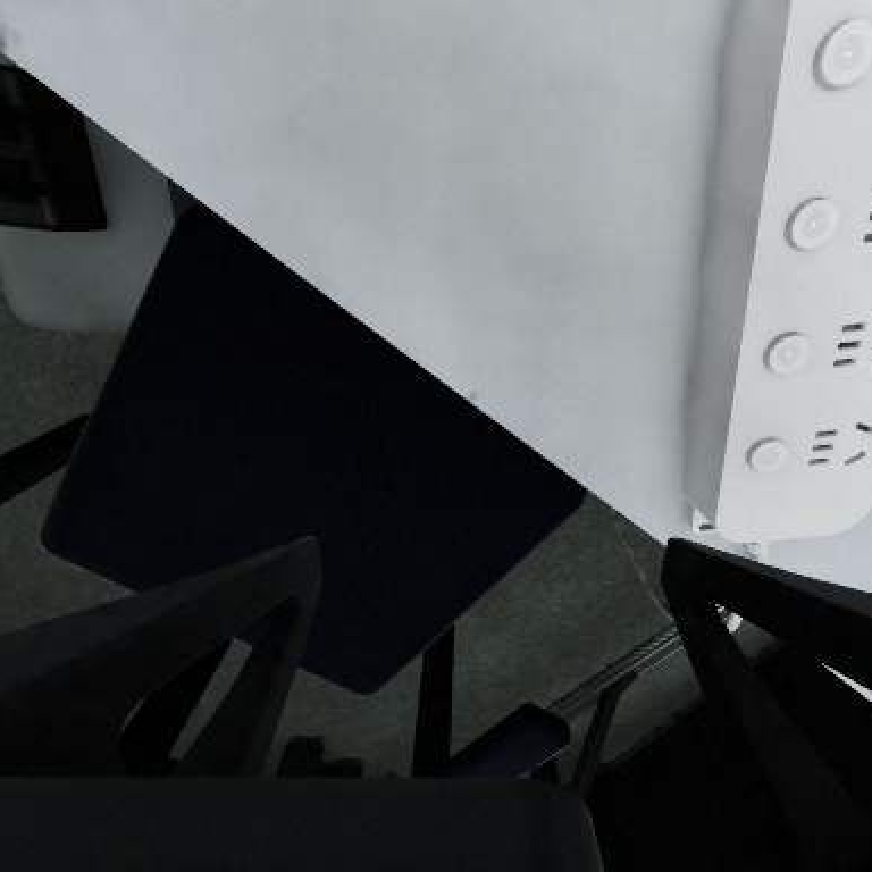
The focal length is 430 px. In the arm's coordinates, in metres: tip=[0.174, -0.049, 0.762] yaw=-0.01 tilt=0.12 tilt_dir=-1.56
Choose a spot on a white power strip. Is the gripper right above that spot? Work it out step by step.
White power strip: at (809, 387)
Going straight down, the gripper lands at: (471, 269)
Error right in the image ≈ 0.122 m
Error up in the image ≈ 0.023 m, after correcting for the viewing angle (in raw pixels, the point is below the landing spot)
Image right, in the arm's axes = (cos(yaw), sin(yaw)) = (cos(-0.01), sin(-0.01)) = (1.000, -0.010)
Image up, in the arm's axes = (-sin(yaw), cos(yaw)) = (0.010, 1.000)
Move = error right × image right + error up × image up = 0.122 × (1.000, -0.010) + 0.023 × (0.010, 1.000) = (0.122, 0.022) m
New position = tip + move = (0.174, -0.049) + (0.122, 0.022) = (0.296, -0.027) m
Distance to move = √(0.122² + 0.022²) = 0.124 m
Lined up (within 0.02 m)? 0.124 ≥ 0.02, so no
